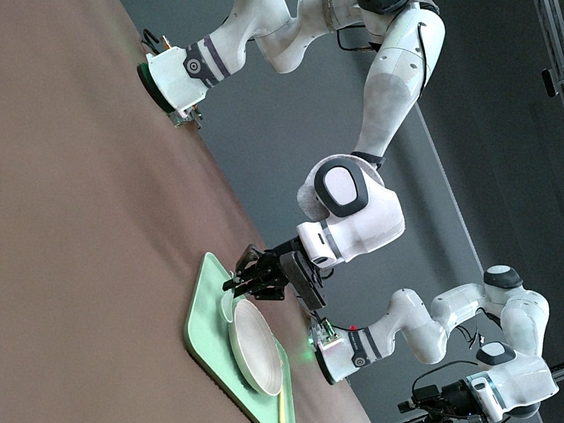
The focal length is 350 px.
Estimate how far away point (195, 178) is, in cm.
92.5
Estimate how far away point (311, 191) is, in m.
0.69
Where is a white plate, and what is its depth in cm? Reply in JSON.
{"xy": [258, 368], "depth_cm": 70.1}
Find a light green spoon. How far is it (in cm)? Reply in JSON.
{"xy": [224, 302], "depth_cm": 64.2}
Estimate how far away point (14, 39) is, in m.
0.49
